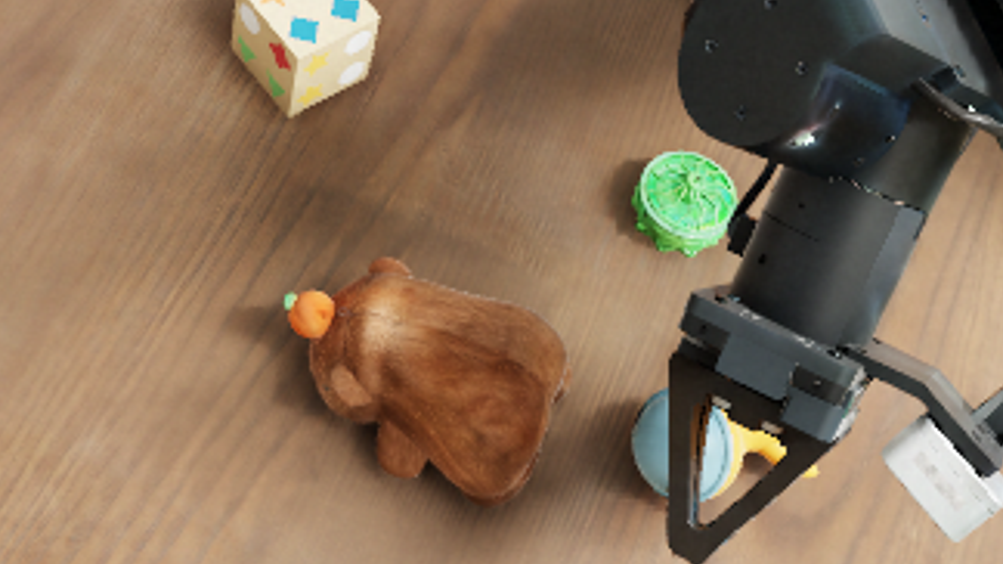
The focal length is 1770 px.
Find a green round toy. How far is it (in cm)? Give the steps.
Position in the image: (679, 190)
Opposite edges: (659, 250), (705, 158)
Size in pixels = sqrt((705 - 659)^2 + (250 - 158)^2) = 103 px
Physical size: about 5.3 cm
Depth = focal length * physical size / size in pixels = 1770 * 5.3 / 103 = 91.1 cm
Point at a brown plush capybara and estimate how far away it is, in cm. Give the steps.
Position in the image: (478, 379)
Opposite edges: (291, 328), (549, 424)
Size in pixels = sqrt((549 - 291)^2 + (424 - 328)^2) = 275 px
Physical size: about 12.4 cm
Depth = focal length * physical size / size in pixels = 1770 * 12.4 / 275 = 79.8 cm
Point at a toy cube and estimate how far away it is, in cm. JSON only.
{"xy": [286, 26], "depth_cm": 84.3}
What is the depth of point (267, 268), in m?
0.843
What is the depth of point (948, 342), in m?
0.917
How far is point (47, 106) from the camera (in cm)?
85.2
